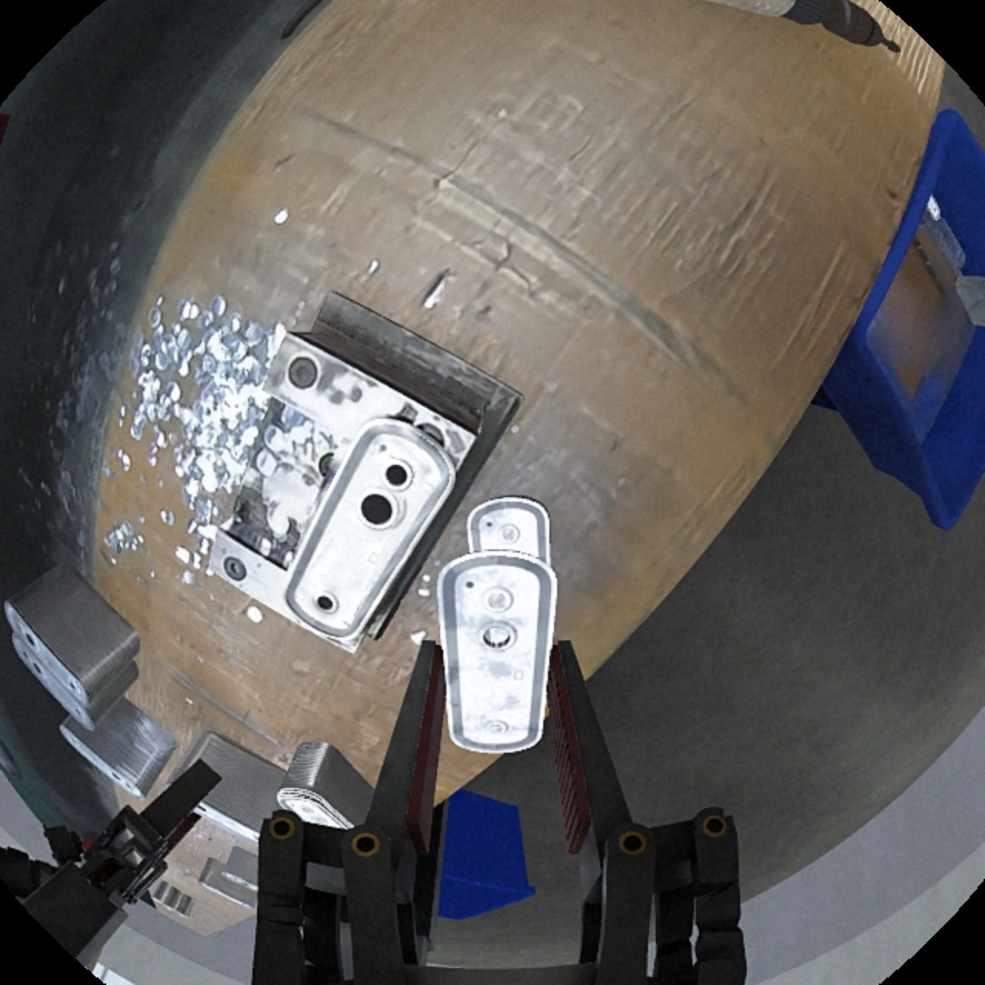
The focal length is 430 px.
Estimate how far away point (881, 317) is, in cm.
39.0
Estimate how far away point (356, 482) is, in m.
0.15
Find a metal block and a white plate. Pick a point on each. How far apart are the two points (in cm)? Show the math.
Metal block: pixel (342, 496), depth ≈ 14.9 cm
White plate: pixel (465, 591), depth ≈ 13.3 cm
Difference across the image ≈ 5.5 cm
Depth difference = 14.9 - 13.3 = 1.6 cm
Distance = √(difference across the image² + depth difference²) = √(5.5² + 1.6²) = 5.7 cm
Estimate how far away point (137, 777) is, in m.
0.22
